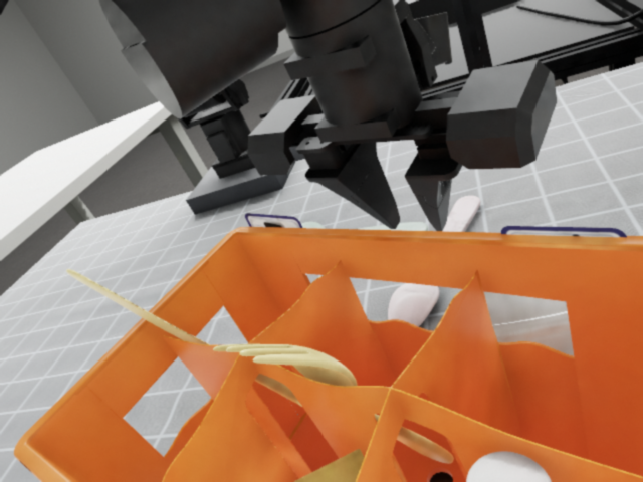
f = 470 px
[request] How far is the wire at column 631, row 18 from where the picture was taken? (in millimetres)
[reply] 640
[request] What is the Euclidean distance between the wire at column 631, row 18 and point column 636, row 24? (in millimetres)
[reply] 24
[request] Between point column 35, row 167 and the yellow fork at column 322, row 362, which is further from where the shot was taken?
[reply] point column 35, row 167
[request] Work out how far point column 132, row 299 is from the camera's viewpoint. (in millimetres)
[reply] 525
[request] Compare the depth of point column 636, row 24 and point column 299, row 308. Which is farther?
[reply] point column 636, row 24
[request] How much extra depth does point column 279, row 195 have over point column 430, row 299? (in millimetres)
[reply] 271
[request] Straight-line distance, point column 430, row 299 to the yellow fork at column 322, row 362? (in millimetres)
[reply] 206
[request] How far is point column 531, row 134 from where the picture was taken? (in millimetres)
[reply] 218
